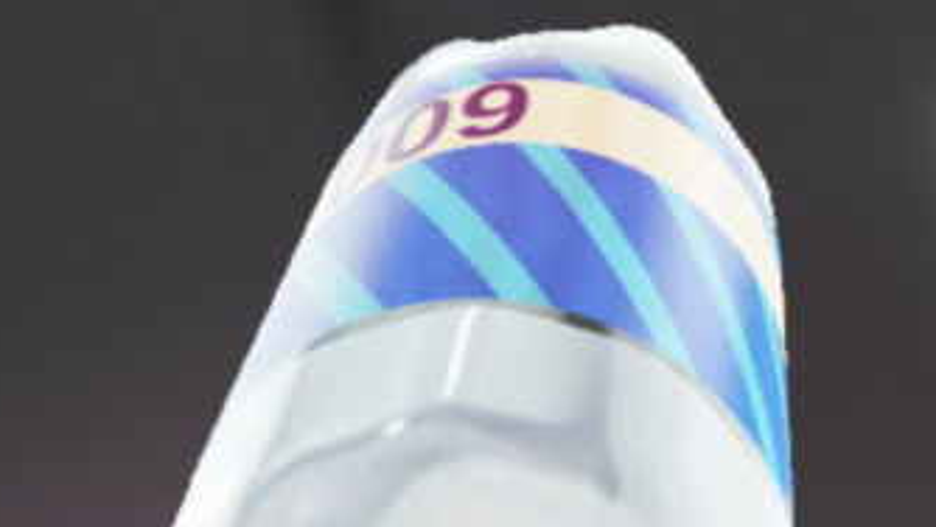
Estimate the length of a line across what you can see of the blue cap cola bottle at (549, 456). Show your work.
Actual size ≈ 5.9 cm
Edges: (201, 456), (789, 456)
Size in the image = 789 - 201 = 588 px
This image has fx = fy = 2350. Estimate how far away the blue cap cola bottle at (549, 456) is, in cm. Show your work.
Depth = focal length · actual size / size in the image = 2350 · 5.9 / 588 = 23.6 cm
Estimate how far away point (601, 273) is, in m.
0.243
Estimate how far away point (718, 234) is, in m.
0.276
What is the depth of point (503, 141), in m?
0.274
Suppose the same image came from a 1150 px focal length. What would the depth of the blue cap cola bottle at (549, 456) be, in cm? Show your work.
Depth = focal length · actual size / size in the image = 1150 · 5.9 / 588 = 11.5 cm
